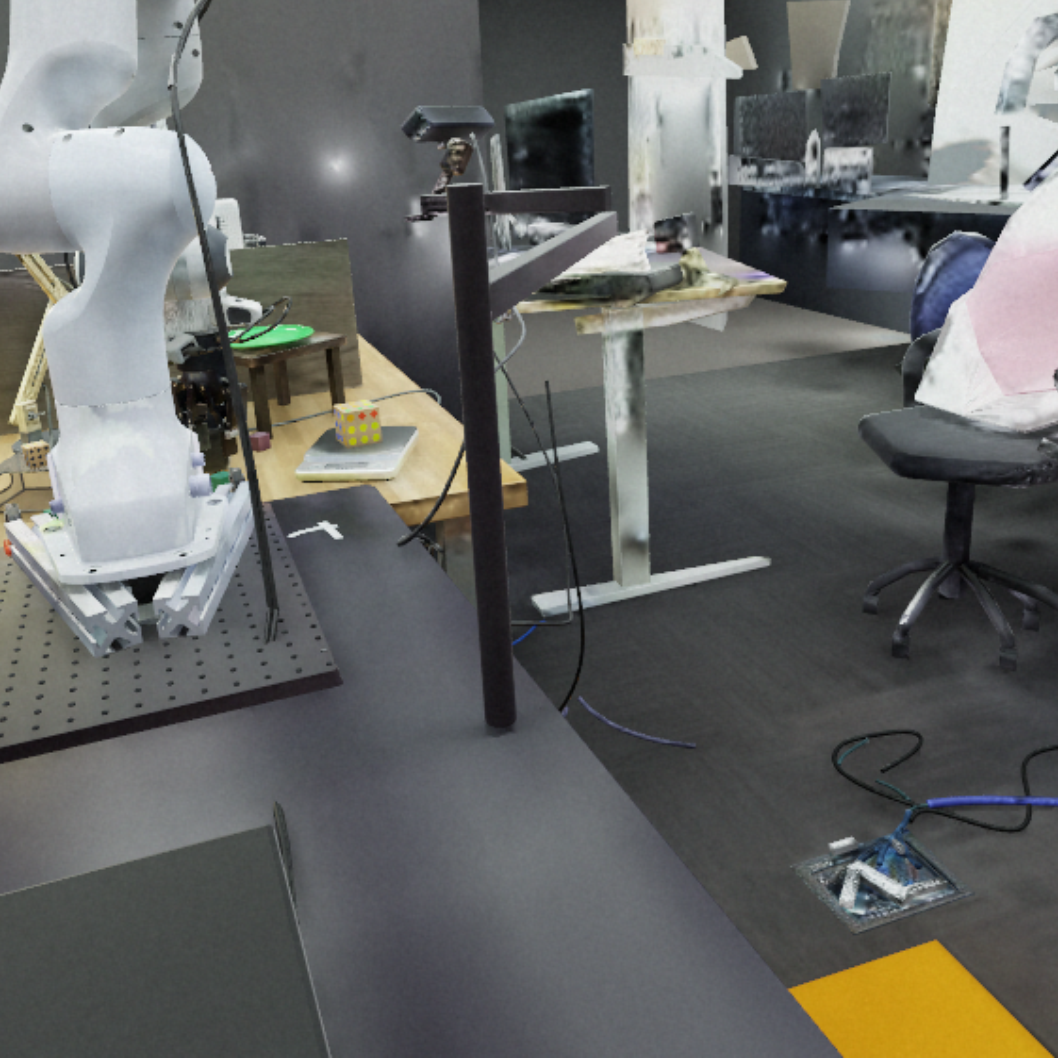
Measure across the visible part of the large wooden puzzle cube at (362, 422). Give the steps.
True size ~ 7.0 cm
Edges: (336, 427), (380, 420)
Size in the image = sqrt((380 - 336)**2 + (427 - 420)**2) = 45 px
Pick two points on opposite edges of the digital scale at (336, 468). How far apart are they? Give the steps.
True size ~ 15.9 cm
Edges: (303, 456), (410, 453)
Size in the image = sqrt((410 - 303)**2 + (456 - 453)**2) = 107 px
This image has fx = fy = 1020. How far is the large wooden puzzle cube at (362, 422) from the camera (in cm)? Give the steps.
Depth = focal length * true size / size in the image = 1020 * 7.0 / 45 = 158.7 cm
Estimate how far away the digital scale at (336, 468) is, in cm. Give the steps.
Depth = focal length * true size / size in the image = 1020 * 15.9 / 107 = 151.6 cm
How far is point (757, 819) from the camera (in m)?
1.810
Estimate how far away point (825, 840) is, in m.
1.748
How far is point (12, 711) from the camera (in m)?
0.811
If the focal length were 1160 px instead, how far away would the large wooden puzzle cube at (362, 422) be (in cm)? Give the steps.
Depth = focal length * true size / size in the image = 1160 * 7.0 / 45 = 180.4 cm
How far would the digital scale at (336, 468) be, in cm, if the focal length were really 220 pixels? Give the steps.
Depth = focal length * true size / size in the image = 220 * 15.9 / 107 = 32.7 cm
